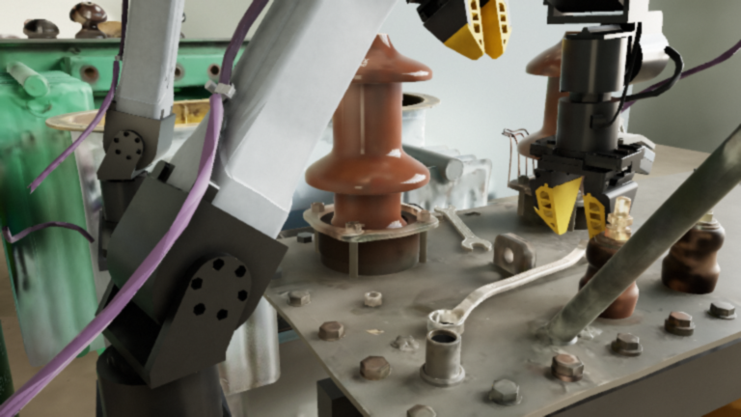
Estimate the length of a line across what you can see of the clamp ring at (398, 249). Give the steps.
True span ≈ 13.0 cm
Opposite edges: (314, 241), (427, 239)
Span in the image = sqrt((427 - 314)^2 + (241 - 239)^2) = 113 px
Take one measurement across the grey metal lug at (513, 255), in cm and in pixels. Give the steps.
True span ≈ 3.8 cm
Opposite edges: (506, 270), (522, 238)
Span in the image = sqrt((522 - 506)^2 + (270 - 238)^2) = 36 px
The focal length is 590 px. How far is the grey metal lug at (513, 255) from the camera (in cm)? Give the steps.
Depth = focal length * true span / span in the image = 590 * 3.8 / 36 = 62.3 cm
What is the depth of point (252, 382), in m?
1.105
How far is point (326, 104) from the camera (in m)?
0.333
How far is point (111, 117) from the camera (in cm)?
67.2
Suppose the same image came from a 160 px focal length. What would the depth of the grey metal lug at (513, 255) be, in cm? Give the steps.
Depth = focal length * true span / span in the image = 160 * 3.8 / 36 = 16.9 cm
